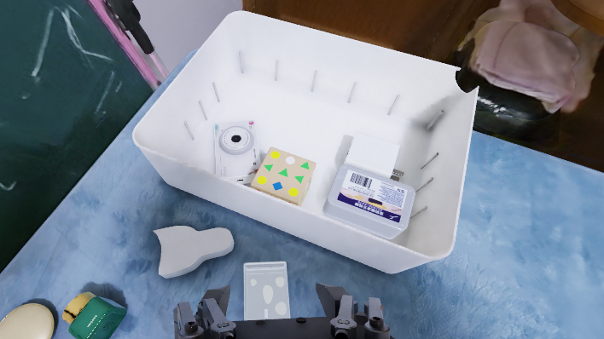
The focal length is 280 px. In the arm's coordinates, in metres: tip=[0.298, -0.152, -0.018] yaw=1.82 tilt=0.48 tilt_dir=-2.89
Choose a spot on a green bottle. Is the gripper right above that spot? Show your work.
Green bottle: at (101, 325)
Spot straight below the gripper: (271, 294)
Offset right in the image ≈ -0.161 m
Offset up in the image ≈ -0.026 m
Image right, in the arm's axes = (cos(yaw), sin(yaw)) = (cos(1.82), sin(1.82)) = (-0.247, 0.969)
Image up, in the arm's axes = (-sin(yaw), cos(yaw)) = (-0.969, -0.247)
Move = offset right · image right + offset up · image up = -0.161 · (-0.247, 0.969) + (-0.026) · (-0.969, -0.247) = (0.065, -0.150) m
New position = tip + move = (0.298, -0.152) + (0.065, -0.150) = (0.363, -0.302) m
Distance to move = √(0.065² + (-0.150)²) = 0.163 m
Lined up (within 0.02 m)? 0.163 ≥ 0.02, so no
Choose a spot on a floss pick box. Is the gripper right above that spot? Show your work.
Floss pick box: at (353, 203)
Spot straight below the gripper: (271, 294)
Offset right in the image ≈ 0.094 m
Offset up in the image ≈ 0.095 m
Image right, in the arm's axes = (cos(yaw), sin(yaw)) = (cos(1.82), sin(1.82)) = (-0.247, 0.969)
Image up, in the arm's axes = (-sin(yaw), cos(yaw)) = (-0.969, -0.247)
Move = offset right · image right + offset up · image up = 0.094 · (-0.247, 0.969) + 0.095 · (-0.969, -0.247) = (-0.115, 0.068) m
New position = tip + move = (0.298, -0.152) + (-0.115, 0.068) = (0.183, -0.084) m
Distance to move = √((-0.115)² + 0.068²) = 0.134 m
Lined up (within 0.02 m)? 0.134 ≥ 0.02, so no
